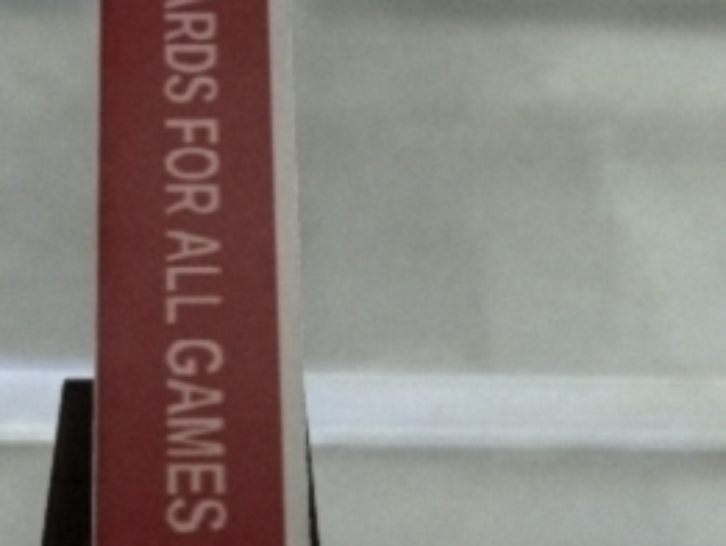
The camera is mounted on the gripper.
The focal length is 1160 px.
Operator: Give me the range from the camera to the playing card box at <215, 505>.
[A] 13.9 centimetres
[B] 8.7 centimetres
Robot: [B]
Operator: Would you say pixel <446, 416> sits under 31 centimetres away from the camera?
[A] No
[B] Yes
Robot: [B]
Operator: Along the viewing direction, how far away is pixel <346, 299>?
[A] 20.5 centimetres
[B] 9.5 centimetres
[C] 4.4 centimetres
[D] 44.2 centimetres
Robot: [A]
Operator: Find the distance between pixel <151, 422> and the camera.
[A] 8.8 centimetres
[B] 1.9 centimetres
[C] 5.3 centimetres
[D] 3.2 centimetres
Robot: [A]
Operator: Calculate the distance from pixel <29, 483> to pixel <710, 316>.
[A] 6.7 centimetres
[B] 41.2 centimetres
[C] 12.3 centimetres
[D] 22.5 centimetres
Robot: [C]
